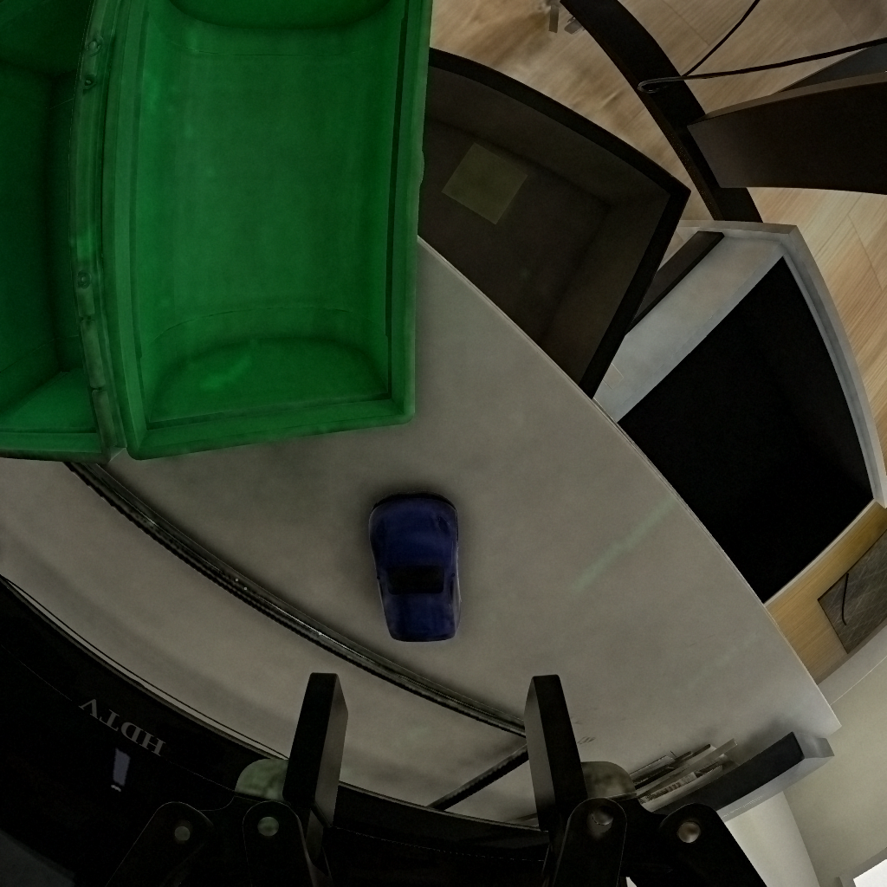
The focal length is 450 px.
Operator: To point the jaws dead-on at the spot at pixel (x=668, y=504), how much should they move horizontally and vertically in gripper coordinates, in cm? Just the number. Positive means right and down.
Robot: 9.7, -1.1
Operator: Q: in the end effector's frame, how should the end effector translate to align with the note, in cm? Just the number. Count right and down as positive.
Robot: 2.8, -15.6
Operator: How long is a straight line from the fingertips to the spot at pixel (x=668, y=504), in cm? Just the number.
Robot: 12.2
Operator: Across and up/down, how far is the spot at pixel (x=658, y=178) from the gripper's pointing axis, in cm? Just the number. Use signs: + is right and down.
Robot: 12.5, -15.8
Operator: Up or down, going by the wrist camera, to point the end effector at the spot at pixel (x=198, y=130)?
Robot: up
